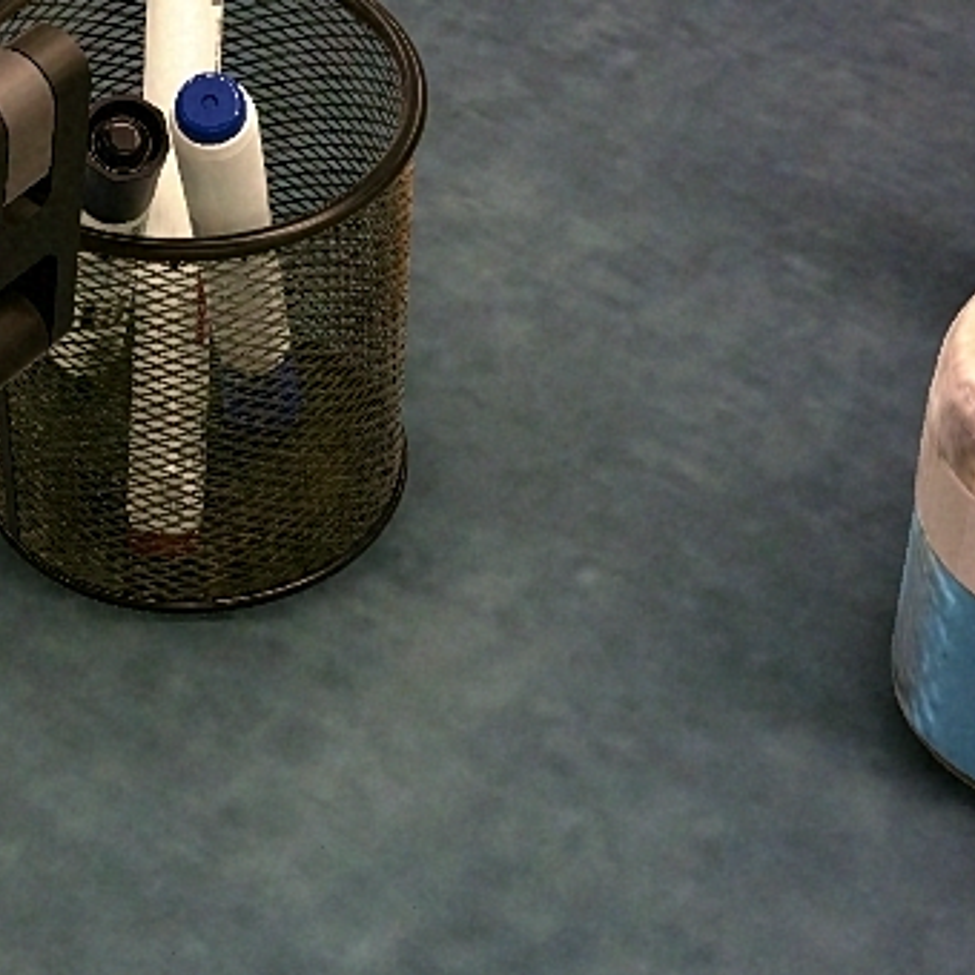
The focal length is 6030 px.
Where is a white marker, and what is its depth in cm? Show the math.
Position in the image: (219, 144)
Opposite edges: (175, 159), (260, 147)
Apparent size = sqrt((260 - 175)^2 + (159 - 147)^2) = 86 px
Actual size: about 1.5 cm
Distance = focal length * actual size / apparent size = 6030 * 1.5 / 86 = 105.2 cm
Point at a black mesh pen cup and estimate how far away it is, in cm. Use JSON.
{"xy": [44, 480], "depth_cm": 113.8}
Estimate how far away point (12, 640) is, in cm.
114.6
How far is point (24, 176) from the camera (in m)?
0.820
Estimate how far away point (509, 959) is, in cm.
108.4
